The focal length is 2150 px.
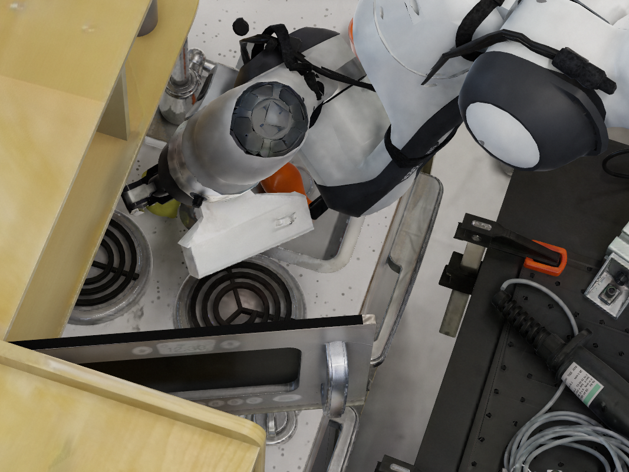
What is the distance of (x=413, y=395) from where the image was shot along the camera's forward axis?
2.766 meters

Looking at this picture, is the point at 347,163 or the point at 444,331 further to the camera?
the point at 444,331

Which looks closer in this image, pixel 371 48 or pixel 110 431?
pixel 110 431

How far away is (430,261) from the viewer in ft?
9.359

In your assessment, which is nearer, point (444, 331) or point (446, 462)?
point (446, 462)

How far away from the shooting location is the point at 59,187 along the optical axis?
1775 mm

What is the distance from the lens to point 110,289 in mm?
2193

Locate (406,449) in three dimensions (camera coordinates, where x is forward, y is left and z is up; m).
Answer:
(2.733, -0.117, -0.271)

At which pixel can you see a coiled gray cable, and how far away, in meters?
(516, 461), 1.924 meters

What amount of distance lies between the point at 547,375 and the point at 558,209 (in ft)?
0.598

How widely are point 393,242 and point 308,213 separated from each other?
0.305 m

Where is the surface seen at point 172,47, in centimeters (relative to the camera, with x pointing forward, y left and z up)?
(204.4, 13.5, 17.9)

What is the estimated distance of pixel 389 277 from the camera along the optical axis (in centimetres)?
248.8

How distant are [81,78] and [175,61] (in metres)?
0.228

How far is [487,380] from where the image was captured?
6.562 feet

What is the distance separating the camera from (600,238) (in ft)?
6.842

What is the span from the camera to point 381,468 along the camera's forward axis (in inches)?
75.66

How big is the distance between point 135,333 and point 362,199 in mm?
318
